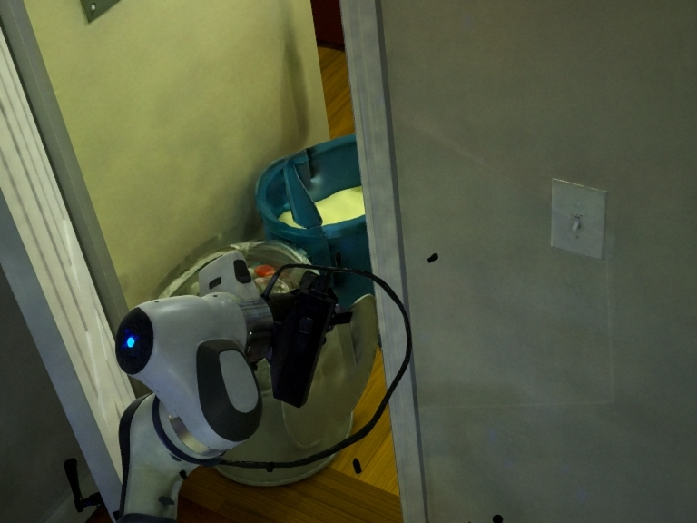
Question: Give the depth of the spot at pixel 412,212 relative to the camera.
Answer: 1.68 m.

Question: I'm trying to figure out how much farther back the spot at pixel 154,229 is than the spot at pixel 359,14. Any idea?
Answer: My estimate is 1.29 m.

Question: Say the depth of the spot at pixel 243,326.
Answer: I'd say 1.19 m.

Question: In this photo, does the spot at pixel 15,239 lie less than 3.2 m from the point the shot was taken from?
Answer: yes

Question: Check which of the spot at pixel 0,8 and the spot at pixel 548,316 is farther from the camera.
Answer: The farther one is the spot at pixel 0,8.

